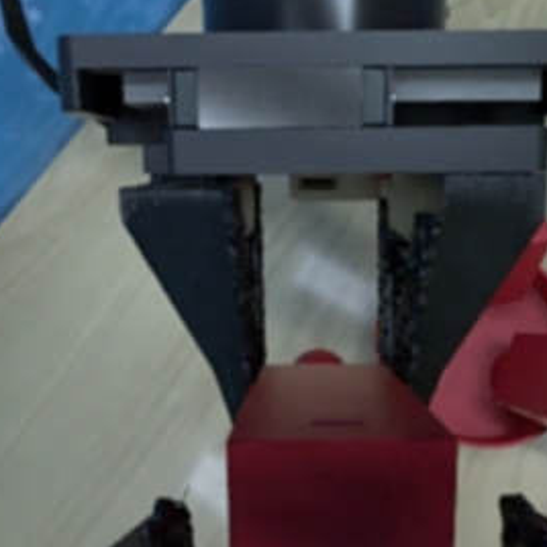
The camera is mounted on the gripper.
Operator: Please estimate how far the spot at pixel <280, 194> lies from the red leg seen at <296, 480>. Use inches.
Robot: About 9.7in.
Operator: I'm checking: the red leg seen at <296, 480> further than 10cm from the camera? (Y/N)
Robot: N.
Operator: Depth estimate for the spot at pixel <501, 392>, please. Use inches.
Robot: It's roughly 8.8in from the lens.
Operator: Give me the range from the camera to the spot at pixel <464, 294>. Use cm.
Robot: Roughly 9.3cm.
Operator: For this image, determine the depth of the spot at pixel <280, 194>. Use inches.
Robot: The spot at pixel <280, 194> sits about 12.0in away.
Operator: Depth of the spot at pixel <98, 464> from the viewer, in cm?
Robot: 29.5cm from the camera.
